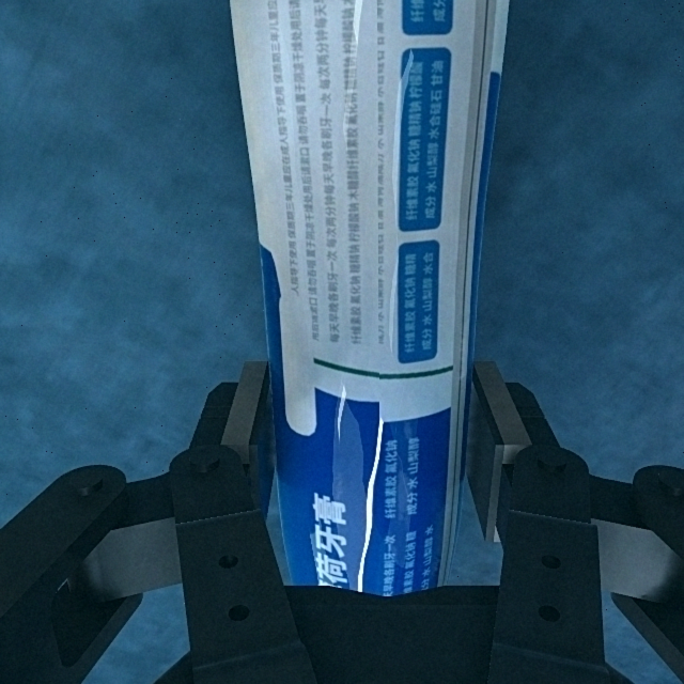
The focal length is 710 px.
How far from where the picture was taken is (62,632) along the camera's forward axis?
11.2 cm

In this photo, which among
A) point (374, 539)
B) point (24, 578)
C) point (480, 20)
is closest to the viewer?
point (24, 578)

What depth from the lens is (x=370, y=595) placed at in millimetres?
96

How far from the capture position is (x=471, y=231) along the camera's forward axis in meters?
0.133

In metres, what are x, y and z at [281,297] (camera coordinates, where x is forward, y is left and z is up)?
(0.135, 0.011, 0.008)

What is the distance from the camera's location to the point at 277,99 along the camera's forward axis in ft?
0.402

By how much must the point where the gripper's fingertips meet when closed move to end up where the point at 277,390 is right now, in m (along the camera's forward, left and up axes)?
(-0.017, 0.019, 0.005)

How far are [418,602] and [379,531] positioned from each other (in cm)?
4.7

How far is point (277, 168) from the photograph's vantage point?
127mm

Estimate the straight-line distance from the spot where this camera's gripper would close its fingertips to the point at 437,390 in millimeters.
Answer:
28

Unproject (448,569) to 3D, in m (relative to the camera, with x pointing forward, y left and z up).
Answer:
(0.157, -0.023, -0.050)

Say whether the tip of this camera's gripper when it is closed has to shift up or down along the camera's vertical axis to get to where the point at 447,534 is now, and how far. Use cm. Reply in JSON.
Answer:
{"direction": "down", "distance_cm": 2.6}

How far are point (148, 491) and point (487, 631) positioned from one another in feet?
0.202

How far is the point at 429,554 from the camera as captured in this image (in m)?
0.148

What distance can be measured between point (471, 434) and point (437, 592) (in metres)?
0.057

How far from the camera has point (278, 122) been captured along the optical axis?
0.406 ft

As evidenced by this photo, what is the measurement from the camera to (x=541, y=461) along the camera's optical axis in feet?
0.388

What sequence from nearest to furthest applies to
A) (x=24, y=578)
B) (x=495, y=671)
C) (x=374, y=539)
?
1. (x=495, y=671)
2. (x=24, y=578)
3. (x=374, y=539)

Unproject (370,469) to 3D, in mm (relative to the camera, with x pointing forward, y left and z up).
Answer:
(137, -5, -25)

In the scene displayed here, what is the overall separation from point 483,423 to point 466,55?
6.7 cm

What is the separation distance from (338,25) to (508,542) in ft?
0.276

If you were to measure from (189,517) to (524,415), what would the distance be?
0.071m

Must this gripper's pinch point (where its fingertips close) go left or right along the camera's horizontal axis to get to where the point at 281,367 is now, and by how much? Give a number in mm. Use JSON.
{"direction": "left", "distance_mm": 18}

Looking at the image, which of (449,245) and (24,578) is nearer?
(24,578)

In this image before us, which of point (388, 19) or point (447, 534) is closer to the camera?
point (388, 19)

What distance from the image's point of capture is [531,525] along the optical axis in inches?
3.87

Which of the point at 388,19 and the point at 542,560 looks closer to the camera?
the point at 542,560
